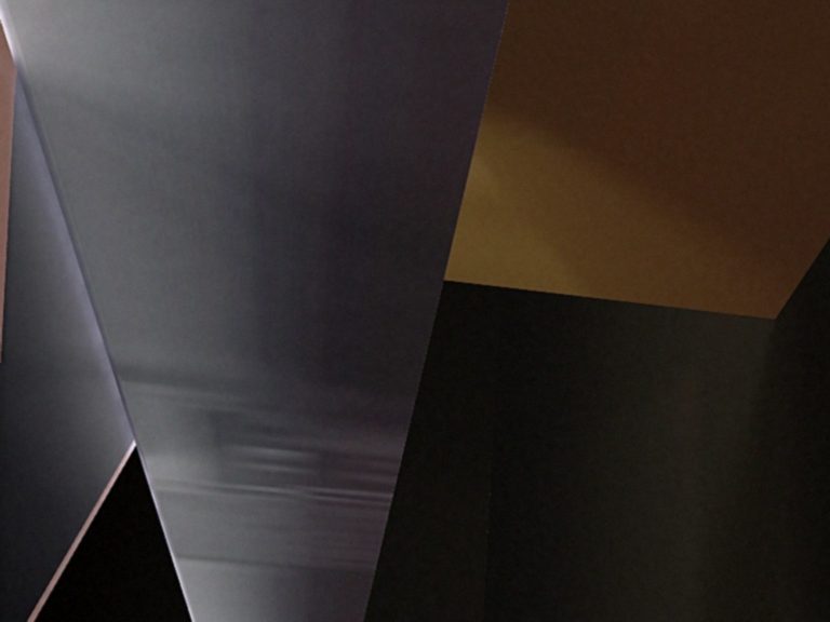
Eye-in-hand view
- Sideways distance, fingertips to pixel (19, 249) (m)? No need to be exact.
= 0.05 to the left
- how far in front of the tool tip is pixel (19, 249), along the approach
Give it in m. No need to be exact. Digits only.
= 0.07
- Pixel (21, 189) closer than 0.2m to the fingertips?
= yep
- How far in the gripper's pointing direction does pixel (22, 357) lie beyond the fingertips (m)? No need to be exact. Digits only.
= 0.08
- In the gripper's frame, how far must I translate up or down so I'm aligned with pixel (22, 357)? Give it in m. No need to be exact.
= 0.02 down
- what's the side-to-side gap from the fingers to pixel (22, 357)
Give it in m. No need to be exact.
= 0.06 to the left
